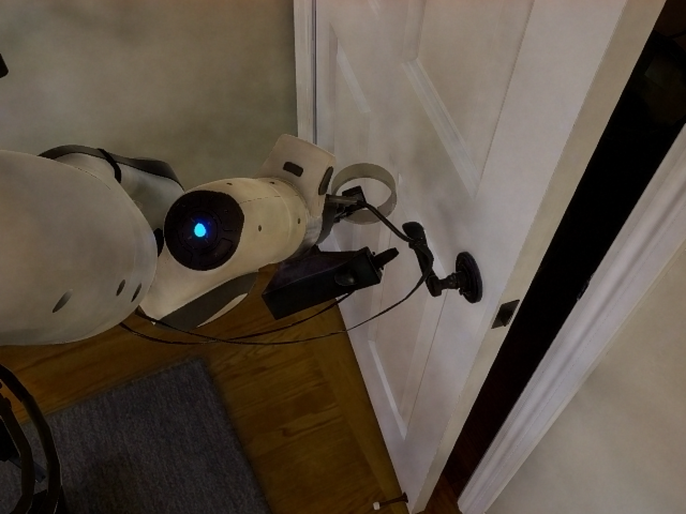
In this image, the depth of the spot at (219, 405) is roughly 168.2 cm.
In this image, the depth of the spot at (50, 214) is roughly 32.7 cm.
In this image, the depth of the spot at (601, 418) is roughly 89.0 cm.
